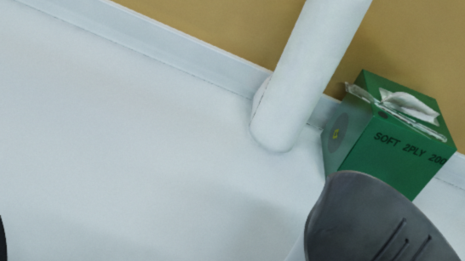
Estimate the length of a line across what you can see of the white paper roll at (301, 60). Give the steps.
True size ≈ 6.2 cm
Edge pixels: (283, 51), (331, 76)
Size in the image = √((331 - 283)² + (76 - 51)²) = 54 px
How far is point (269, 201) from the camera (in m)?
0.561
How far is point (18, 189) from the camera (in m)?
0.435
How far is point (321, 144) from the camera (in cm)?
68.8
